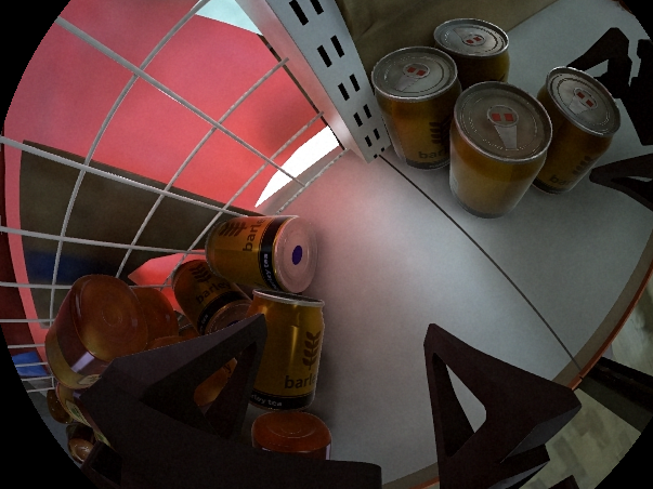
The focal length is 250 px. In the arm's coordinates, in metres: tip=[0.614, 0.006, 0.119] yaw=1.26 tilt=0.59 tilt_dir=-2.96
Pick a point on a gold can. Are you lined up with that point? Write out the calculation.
Gold can: at (263, 253)
Where the gripper would land: (382, 310)
Gap right in the picture ~ -0.079 m
Gap up in the picture ~ 0.039 m
Picture right, in the arm's axes = (cos(yaw), sin(yaw)) = (cos(1.26), sin(1.26)) = (0.306, 0.952)
Picture up, in the arm's axes = (-sin(yaw), cos(yaw)) = (-0.952, 0.306)
Move = gap right * picture right + gap up * picture up = -0.079 * (0.306, 0.952) + 0.039 * (-0.952, 0.306) = (-0.061, -0.063) m
New position = tip + move = (0.614, 0.006) + (-0.061, -0.063) = (0.553, -0.057) m
Length of the move = sqrt((-0.061)**2 + (-0.063)**2) = 0.088 m
Lined up (within 0.02 m)? 0.088 >= 0.02, so no
